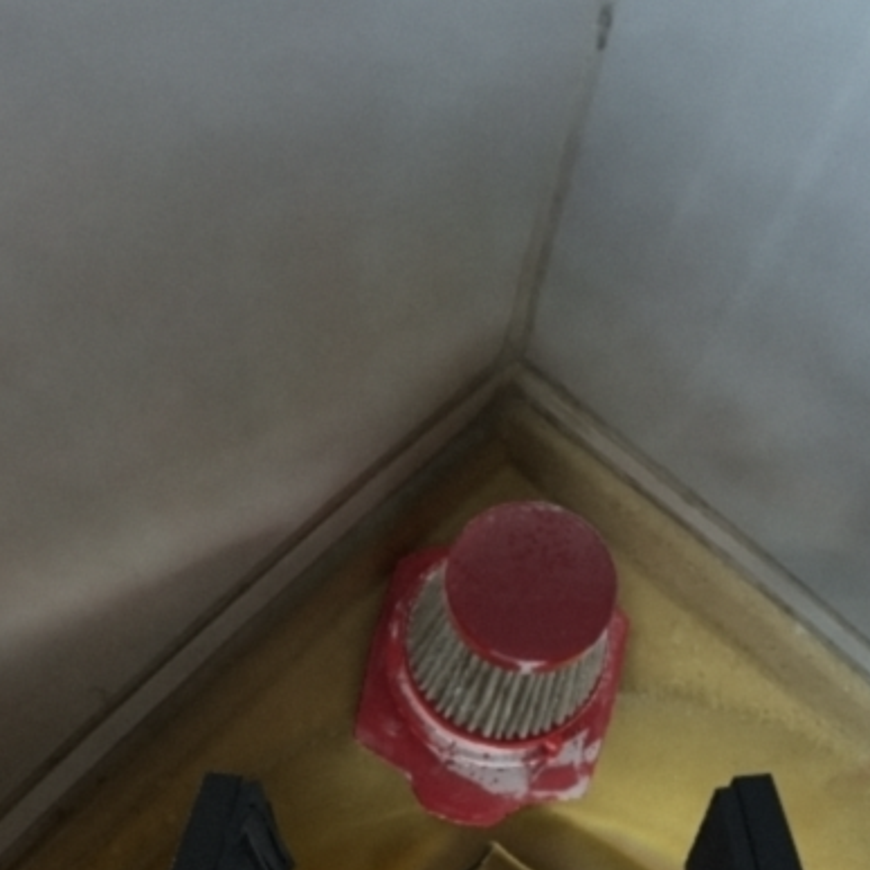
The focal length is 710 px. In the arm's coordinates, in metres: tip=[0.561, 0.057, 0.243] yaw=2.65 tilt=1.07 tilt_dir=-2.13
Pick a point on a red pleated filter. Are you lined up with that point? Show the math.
Red pleated filter: at (540, 644)
Where the gripper would land if lowered vertically: (433, 846)
Gap right in the image ≈ 0.019 m
Gap up in the image ≈ 0.051 m
Image right, in the arm's axes = (cos(yaw), sin(yaw)) = (cos(2.65), sin(2.65)) = (-0.882, 0.472)
Image up, in the arm's axes = (-sin(yaw), cos(yaw)) = (-0.472, -0.882)
Move = gap right × image right + gap up × image up = 0.019 × (-0.882, 0.472) + 0.051 × (-0.472, -0.882) = (-0.041, -0.036) m
New position = tip + move = (0.561, 0.057) + (-0.041, -0.036) = (0.520, 0.021) m
Distance to move = √((-0.041)² + (-0.036)²) = 0.055 m
Lined up (within 0.02 m)? 0.055 ≥ 0.02, so no
